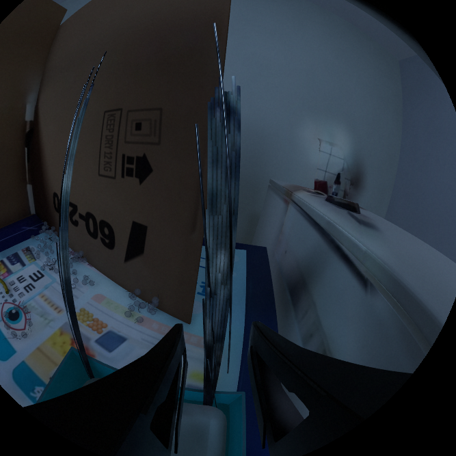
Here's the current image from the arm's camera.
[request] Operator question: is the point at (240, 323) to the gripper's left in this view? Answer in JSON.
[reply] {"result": false}
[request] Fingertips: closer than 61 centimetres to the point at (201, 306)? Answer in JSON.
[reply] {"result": true}
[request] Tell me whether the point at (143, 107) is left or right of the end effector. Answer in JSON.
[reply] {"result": "left"}
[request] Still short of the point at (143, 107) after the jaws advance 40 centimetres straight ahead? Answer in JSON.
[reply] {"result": false}
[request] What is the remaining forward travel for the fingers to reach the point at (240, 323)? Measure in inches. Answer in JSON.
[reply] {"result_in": 8.2}
